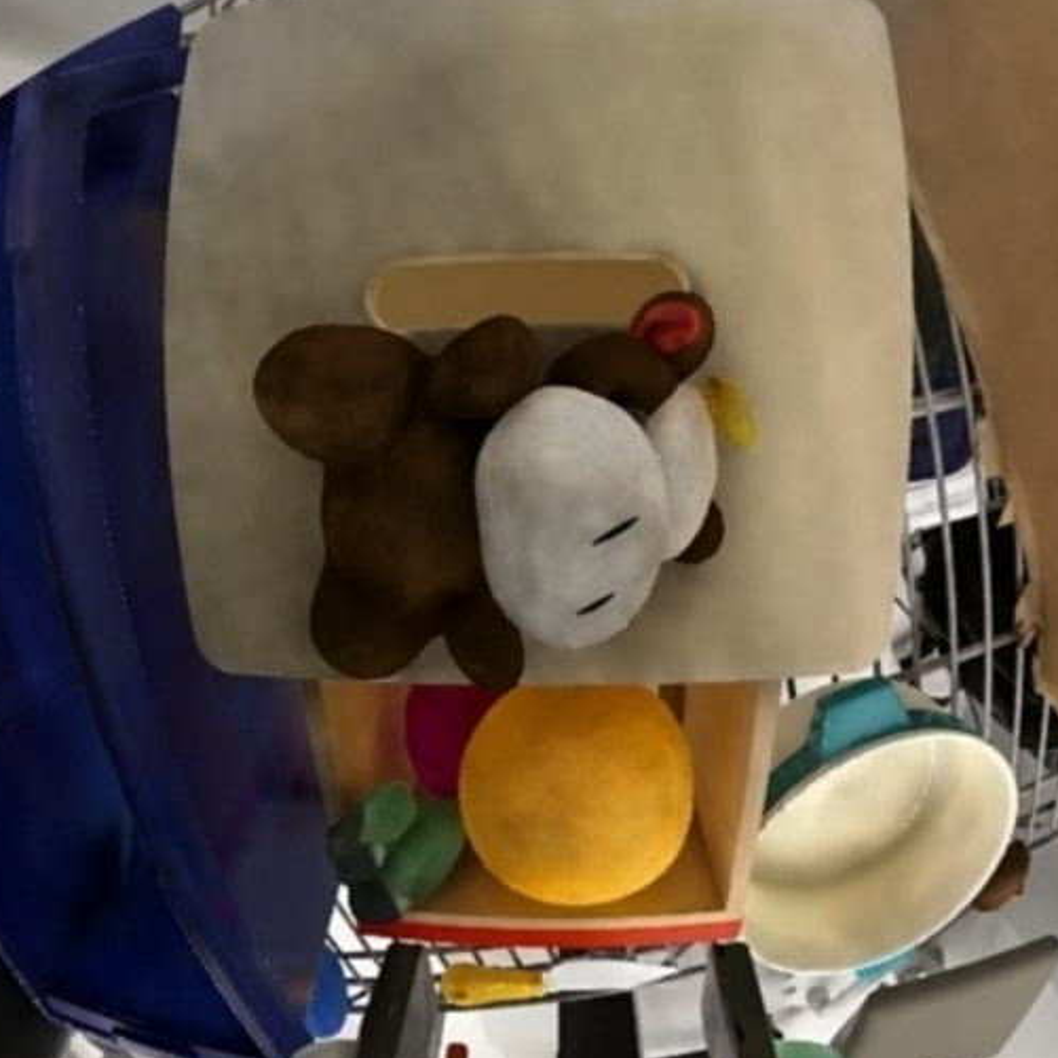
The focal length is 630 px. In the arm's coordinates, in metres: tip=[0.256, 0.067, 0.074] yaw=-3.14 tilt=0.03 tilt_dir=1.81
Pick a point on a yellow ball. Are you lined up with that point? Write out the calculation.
Yellow ball: pixel (626, 773)
Spot straight below the gripper: (570, 887)
Offset right in the image ≈ 0.013 m
Offset up in the image ≈ 0.028 m
Image right, in the arm's axes = (cos(yaw), sin(yaw)) = (cos(-3.14), sin(-3.14)) = (-1.000, -0.002)
Image up, in the arm's axes = (-sin(yaw), cos(yaw)) = (0.002, -1.000)
Move = offset right * image right + offset up * image up = 0.013 * (-1.000, -0.002) + 0.028 * (0.002, -1.000) = (-0.013, -0.028) m
Goal = tip + move = (0.256, 0.067) + (-0.013, -0.028) = (0.243, 0.039) m
Length of the move = sqrt((-0.013)^2 + (-0.028)^2) = 0.031 m
Lined up (within 0.02 m)? 0.031 >= 0.02, so no
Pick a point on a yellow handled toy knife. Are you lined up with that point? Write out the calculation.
Yellow handled toy knife: pixel (467, 991)
Spot straight below the gripper: (570, 887)
Offset right in the image ≈ -0.054 m
Offset up in the image ≈ -0.175 m
Image right, in the arm's axes = (cos(yaw), sin(yaw)) = (cos(-3.14), sin(-3.14)) = (-1.000, -0.002)
Image up, in the arm's axes = (-sin(yaw), cos(yaw)) = (0.002, -1.000)
Move = offset right * image right + offset up * image up = -0.054 * (-1.000, -0.002) + (-0.175) * (0.002, -1.000) = (0.054, 0.175) m
Goal = tip + move = (0.256, 0.067) + (0.054, 0.175) = (0.310, 0.242) m
Length of the move = sqrt(0.054^2 + 0.175^2) = 0.183 m
Lined up (within 0.02 m)? 0.183 >= 0.02, so no
